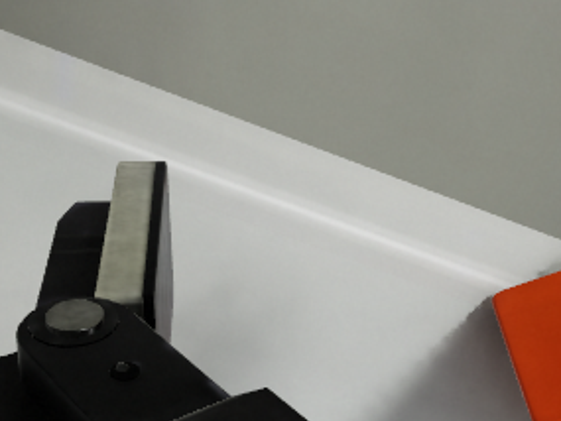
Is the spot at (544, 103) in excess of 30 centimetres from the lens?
yes

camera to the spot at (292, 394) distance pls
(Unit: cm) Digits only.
29.7

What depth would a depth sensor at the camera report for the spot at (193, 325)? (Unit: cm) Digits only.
28.6

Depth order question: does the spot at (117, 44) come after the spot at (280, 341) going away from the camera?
yes

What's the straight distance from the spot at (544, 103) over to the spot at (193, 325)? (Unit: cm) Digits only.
24.2

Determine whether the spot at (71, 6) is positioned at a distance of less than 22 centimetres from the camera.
no

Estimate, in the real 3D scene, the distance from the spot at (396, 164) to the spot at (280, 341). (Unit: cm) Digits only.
21.4

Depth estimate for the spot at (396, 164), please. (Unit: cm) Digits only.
49.1

